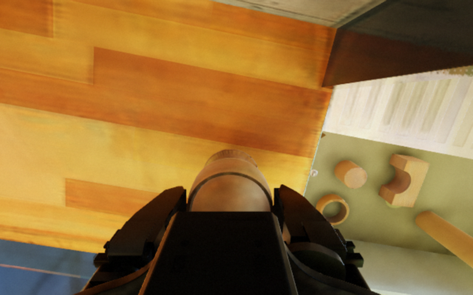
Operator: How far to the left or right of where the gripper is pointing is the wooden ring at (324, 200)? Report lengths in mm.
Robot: Right 123 millimeters.
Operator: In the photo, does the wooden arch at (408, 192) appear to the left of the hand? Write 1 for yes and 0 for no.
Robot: 0
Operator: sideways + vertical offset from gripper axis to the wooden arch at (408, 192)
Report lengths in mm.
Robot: Right 220 millimeters and down 77 millimeters.
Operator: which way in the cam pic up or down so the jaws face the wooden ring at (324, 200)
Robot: Down.
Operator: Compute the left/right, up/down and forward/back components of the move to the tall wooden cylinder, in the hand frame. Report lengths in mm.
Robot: Right 268 millimeters, down 121 millimeters and forward 115 millimeters.
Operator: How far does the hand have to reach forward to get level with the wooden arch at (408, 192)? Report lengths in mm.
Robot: 139 millimeters.
